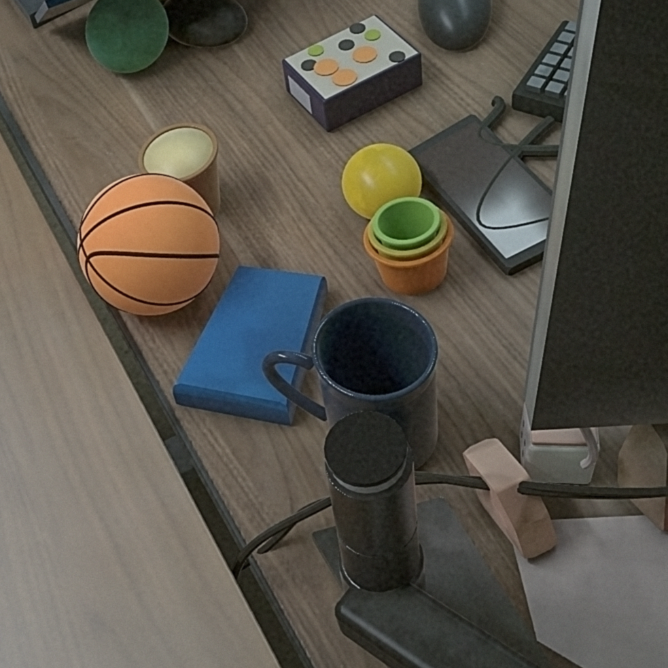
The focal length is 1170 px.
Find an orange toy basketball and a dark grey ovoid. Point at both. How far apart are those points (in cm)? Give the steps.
Orange toy basketball: pixel (162, 230), depth ≈ 86.3 cm
Dark grey ovoid: pixel (441, 1), depth ≈ 108.0 cm
Gap across the image ≈ 33.5 cm
Depth gap = 108.0 - 86.3 = 21.7 cm
Distance = √(gap across the image² + depth gap²) = √(33.5² + 21.7²) = 39.9 cm
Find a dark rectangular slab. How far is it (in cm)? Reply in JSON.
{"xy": [455, 178], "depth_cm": 96.9}
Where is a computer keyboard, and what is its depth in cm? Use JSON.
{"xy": [549, 68], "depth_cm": 101.4}
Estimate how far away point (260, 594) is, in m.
1.706
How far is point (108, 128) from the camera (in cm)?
109.8
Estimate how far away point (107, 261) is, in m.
0.871
